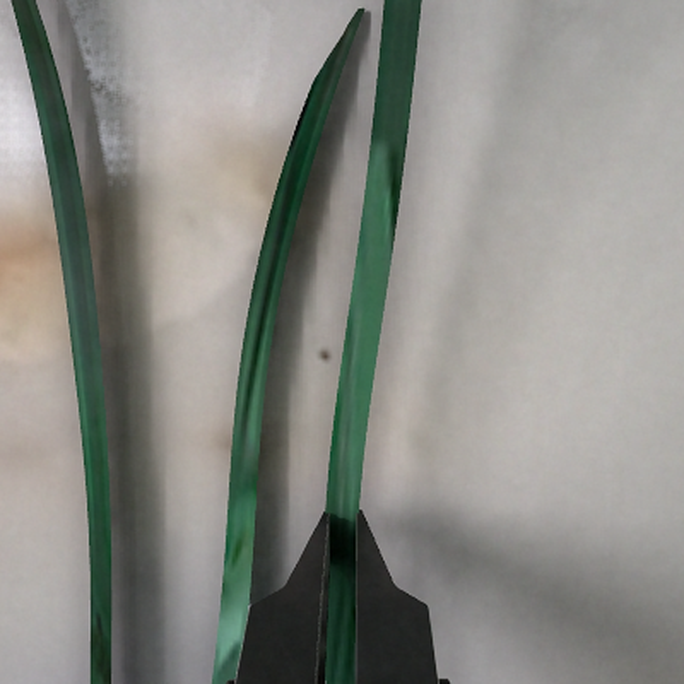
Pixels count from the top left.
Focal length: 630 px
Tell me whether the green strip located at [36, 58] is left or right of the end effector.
left
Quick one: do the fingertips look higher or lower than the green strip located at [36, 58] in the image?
Lower.
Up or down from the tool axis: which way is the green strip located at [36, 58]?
Up.
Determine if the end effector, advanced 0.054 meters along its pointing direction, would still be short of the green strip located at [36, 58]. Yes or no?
No.
